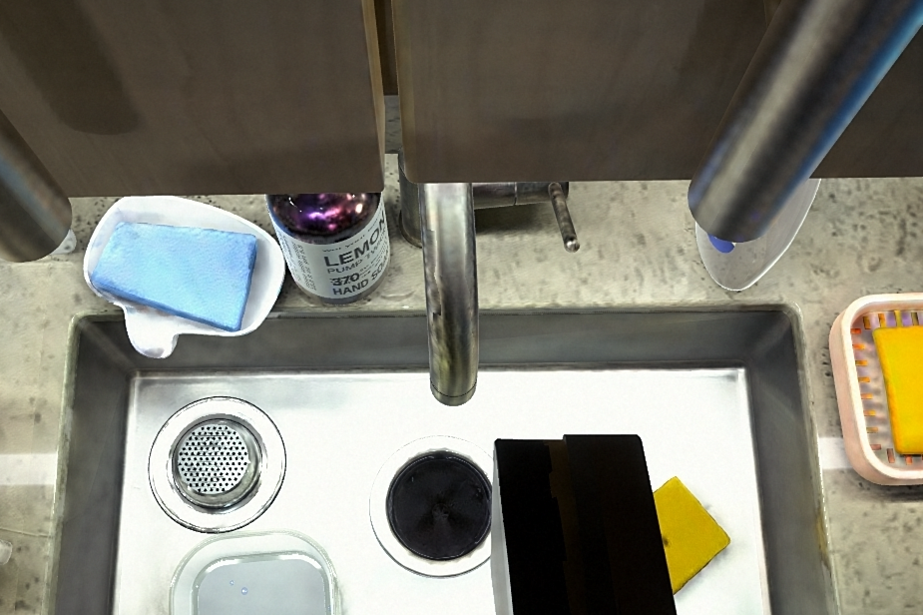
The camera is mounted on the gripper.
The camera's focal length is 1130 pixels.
Estimate depth: the small tray located at [844, 334].

Around 759 millimeters.

Planning a pinch grasp on the blue sponge located at [148, 253]: how wide is it?

63 millimeters

I'm curious how long the blue sponge located at [148, 253] is.

I make the blue sponge located at [148, 253] about 107 millimeters.

What does the sink strainer measure across?

Around 115 millimeters, I'd say.

